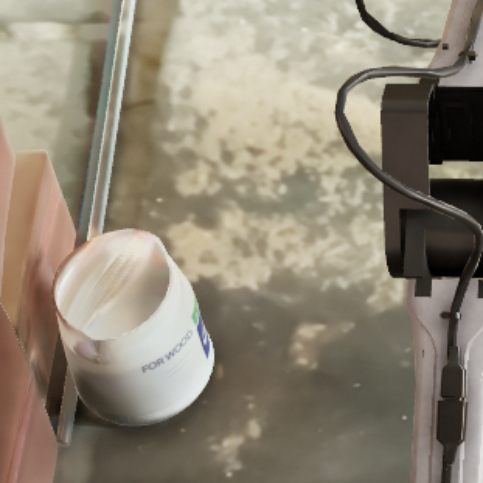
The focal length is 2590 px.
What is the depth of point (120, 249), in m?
1.85
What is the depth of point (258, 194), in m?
1.99
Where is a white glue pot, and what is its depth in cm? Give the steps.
Position in the image: (137, 373)
Endpoints: (100, 234), (162, 420)
Apparent span = √((162 − 100)² + (420 − 234)²) = 196 px
Real span ≈ 14.1 cm
Depth = focal length × real span / apparent span = 2590 × 14.1 / 196 = 186.3 cm
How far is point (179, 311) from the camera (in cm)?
181.6
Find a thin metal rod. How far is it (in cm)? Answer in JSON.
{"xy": [100, 194], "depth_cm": 198.8}
